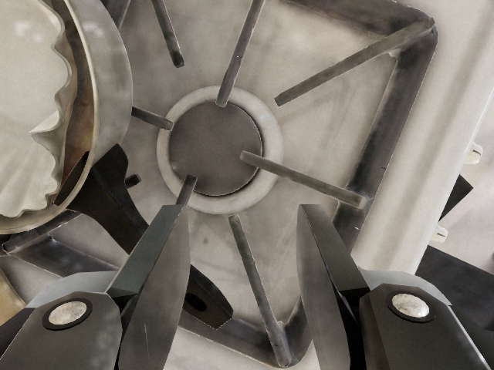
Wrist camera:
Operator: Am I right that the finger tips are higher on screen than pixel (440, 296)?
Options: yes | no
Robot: yes
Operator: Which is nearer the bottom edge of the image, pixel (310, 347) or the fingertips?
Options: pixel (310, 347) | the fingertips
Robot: pixel (310, 347)
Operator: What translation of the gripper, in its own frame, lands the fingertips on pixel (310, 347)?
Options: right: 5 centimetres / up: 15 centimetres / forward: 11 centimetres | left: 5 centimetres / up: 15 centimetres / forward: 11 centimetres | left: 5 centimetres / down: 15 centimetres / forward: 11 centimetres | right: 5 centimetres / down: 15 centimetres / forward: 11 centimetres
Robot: right: 5 centimetres / down: 15 centimetres / forward: 11 centimetres
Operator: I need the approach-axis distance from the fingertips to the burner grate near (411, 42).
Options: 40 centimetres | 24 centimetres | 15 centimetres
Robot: 15 centimetres
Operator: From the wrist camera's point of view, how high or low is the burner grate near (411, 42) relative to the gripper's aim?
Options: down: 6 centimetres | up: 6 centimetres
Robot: up: 6 centimetres
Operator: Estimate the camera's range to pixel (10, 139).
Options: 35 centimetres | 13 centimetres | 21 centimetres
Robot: 21 centimetres
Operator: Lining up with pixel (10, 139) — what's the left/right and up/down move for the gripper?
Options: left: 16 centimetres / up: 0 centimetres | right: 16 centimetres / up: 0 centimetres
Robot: left: 16 centimetres / up: 0 centimetres
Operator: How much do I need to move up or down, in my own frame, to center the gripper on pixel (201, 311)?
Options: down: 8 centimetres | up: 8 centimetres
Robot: down: 8 centimetres
